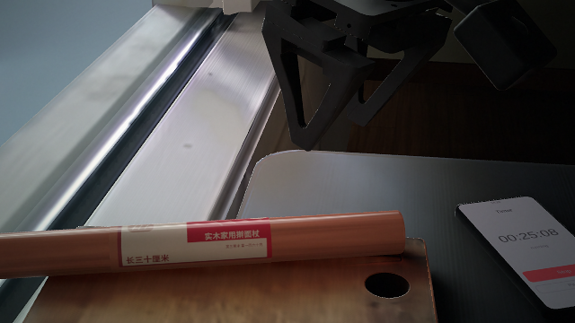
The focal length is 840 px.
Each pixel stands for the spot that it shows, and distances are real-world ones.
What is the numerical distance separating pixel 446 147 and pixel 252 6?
127.6 cm

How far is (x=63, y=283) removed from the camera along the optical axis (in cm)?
56.6

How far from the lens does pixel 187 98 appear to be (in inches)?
37.59

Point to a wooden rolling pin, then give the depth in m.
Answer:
[183,240], 0.567 m

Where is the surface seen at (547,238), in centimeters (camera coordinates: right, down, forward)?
(20.1, 5.9, 64.8)

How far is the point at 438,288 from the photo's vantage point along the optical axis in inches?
23.76

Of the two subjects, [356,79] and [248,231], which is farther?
[248,231]

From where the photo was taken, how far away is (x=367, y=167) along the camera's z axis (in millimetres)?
778

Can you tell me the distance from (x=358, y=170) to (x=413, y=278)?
0.699 feet

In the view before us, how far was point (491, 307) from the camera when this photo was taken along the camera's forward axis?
0.58m

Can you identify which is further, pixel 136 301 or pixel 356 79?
pixel 136 301

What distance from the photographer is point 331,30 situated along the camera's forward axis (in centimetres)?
46.4

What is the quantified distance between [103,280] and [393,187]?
28.4 centimetres

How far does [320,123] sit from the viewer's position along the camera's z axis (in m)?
0.49

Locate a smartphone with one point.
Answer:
[508, 224]

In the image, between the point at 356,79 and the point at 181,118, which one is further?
the point at 181,118

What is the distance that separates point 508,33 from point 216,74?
638 mm

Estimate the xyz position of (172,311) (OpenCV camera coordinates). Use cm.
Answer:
(-7.3, 9.7, 53.9)

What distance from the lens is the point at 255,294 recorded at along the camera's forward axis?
0.56 metres
